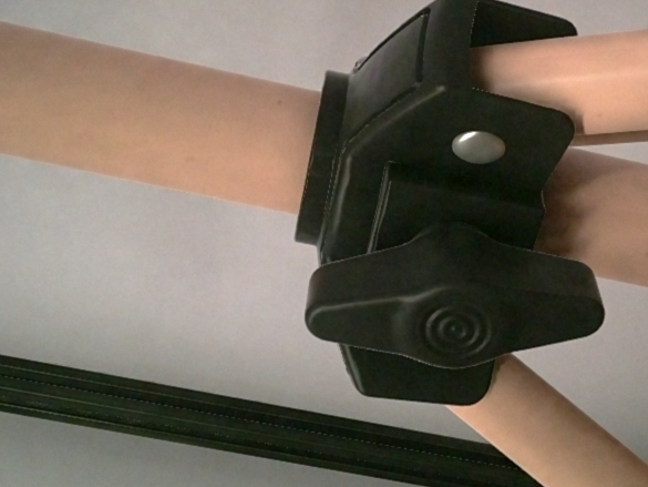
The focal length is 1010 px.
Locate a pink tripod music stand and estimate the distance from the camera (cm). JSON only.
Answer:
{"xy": [471, 253], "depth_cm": 12.3}

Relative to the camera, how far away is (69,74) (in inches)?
5.56

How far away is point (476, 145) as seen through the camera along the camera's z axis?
0.414ft

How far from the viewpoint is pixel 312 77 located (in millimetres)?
573

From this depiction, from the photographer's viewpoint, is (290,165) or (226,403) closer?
(290,165)

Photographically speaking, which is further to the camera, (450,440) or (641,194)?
(450,440)

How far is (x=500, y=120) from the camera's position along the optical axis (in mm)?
123

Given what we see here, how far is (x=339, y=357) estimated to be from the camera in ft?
2.391

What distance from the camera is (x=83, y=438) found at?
75.9 cm

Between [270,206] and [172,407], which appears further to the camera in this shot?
[172,407]

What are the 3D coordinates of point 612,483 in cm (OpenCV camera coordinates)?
(4.3, 3.6, 14.7)

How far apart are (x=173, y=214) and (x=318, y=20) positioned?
17.4 centimetres

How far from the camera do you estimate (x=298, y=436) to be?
2.467 ft

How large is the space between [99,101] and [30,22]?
46.1 centimetres

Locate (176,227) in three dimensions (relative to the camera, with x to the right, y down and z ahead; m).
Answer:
(-0.094, -0.010, 0.662)

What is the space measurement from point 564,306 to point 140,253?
0.582m

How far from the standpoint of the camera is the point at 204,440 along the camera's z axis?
0.761 meters
